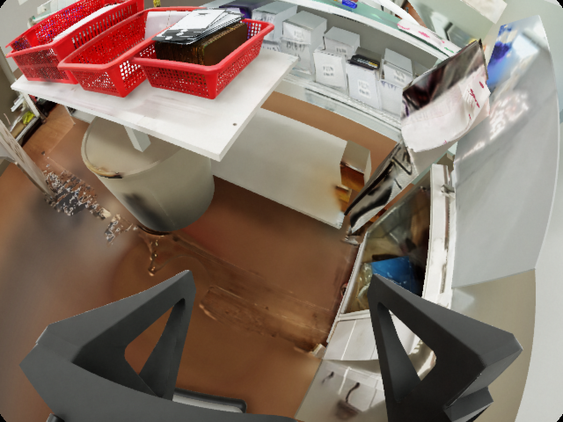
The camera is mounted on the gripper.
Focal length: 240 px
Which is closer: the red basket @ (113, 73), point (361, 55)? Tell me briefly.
That's the red basket @ (113, 73).
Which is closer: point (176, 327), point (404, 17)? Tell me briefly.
That's point (176, 327).
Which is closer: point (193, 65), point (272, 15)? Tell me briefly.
That's point (193, 65).
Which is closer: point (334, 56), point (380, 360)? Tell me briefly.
That's point (380, 360).
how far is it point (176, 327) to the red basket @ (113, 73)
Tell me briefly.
About 0.401 m, straight-line.
